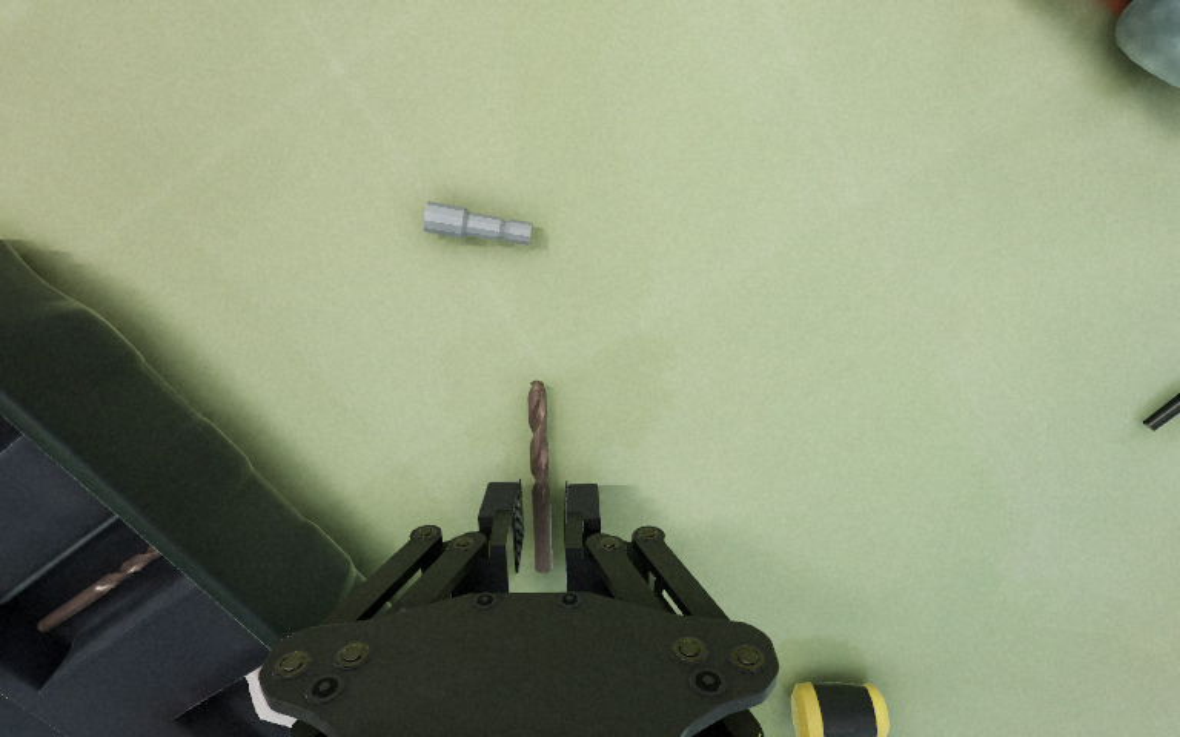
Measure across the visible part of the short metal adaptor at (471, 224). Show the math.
True size ≈ 2.5 cm
Endpoints: (424, 216), (531, 234)
Size in pixels = √((531 − 424)² + (234 − 216)²) = 109 px
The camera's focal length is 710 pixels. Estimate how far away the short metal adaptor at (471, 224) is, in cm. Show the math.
Depth = focal length × true size / size in pixels = 710 × 2.5 / 109 = 16.3 cm
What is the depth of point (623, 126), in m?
0.165
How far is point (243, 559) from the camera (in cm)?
16.7
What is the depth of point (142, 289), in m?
0.180
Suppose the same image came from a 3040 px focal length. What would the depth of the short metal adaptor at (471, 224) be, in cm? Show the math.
Depth = focal length × true size / size in pixels = 3040 × 2.5 / 109 = 69.7 cm
